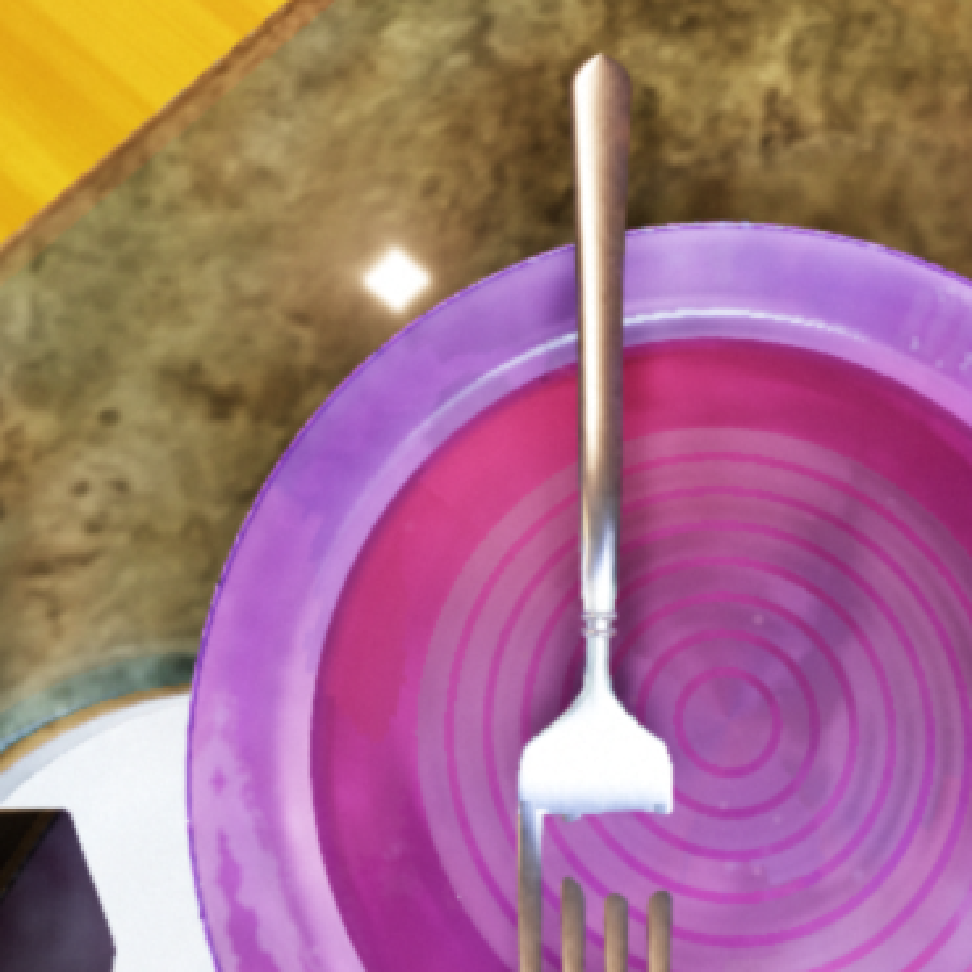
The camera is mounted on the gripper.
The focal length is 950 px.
**Question:** If I wanted my jaws lined up with the silver fork @ (600,765), how far would I slide sideways? Measure in inches.
**Answer:** Right 0.2 inches

**Question:** If I wanted my jaws lined up with point (513,82), how far would I slide sideways? Measure in inches.
**Answer:** Left 0.5 inches

**Question:** My camera shows point (513,82); should I move up or down in this frame to point straight at it?
**Answer:** Up

**Question:** what's the forward distance to the silver fork @ (600,765) from the fingertips along the tool axis
Measure in inches.
**Answer:** 2.0 inches

